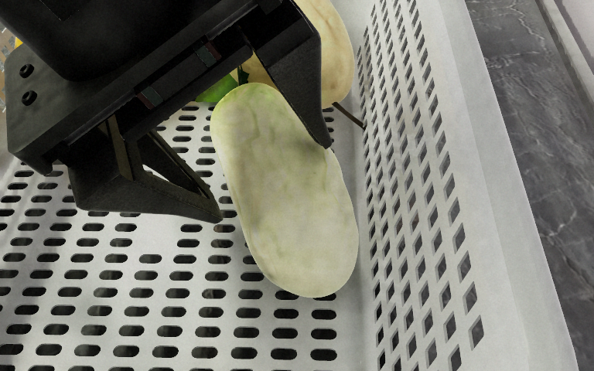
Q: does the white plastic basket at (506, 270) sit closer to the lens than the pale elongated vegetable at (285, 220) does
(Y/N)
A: Y
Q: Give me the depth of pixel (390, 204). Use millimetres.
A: 252 millimetres
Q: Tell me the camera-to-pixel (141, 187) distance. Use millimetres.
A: 223 millimetres
